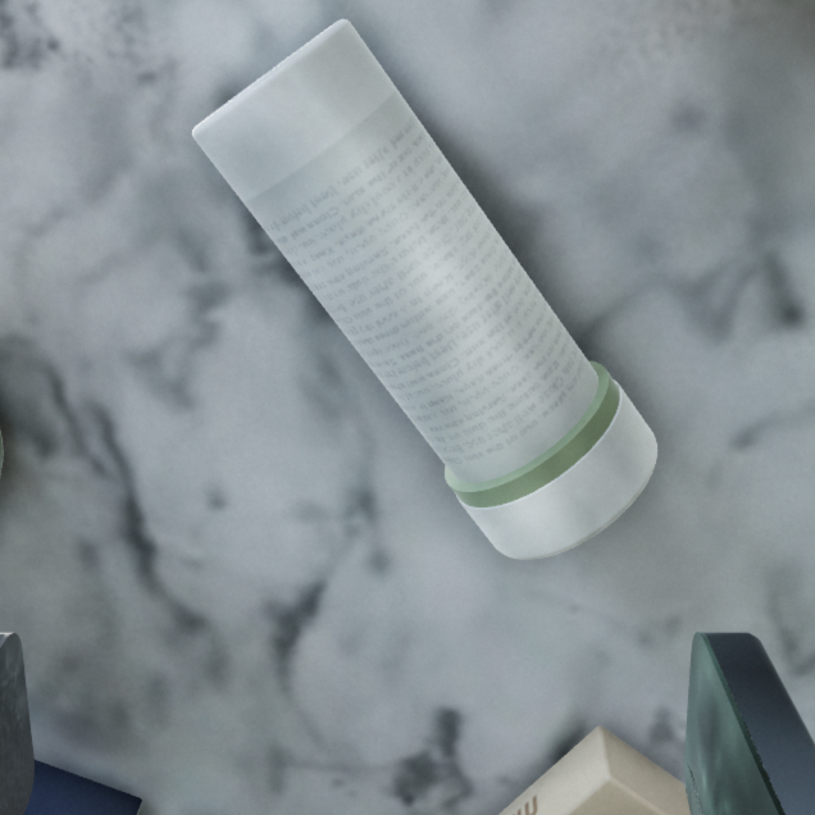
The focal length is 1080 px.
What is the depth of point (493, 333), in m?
0.16
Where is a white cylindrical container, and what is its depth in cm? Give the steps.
Position in the image: (493, 358)
Edge pixels: (266, 73), (561, 474)
Apparent size = sqrt((561 - 266)**2 + (474 - 73)**2) = 498 px
Actual size ~ 7.4 cm
Distance = focal length * actual size / apparent size = 1080 * 7.4 / 498 = 16.0 cm
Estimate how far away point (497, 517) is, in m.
0.17
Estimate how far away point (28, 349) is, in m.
0.20
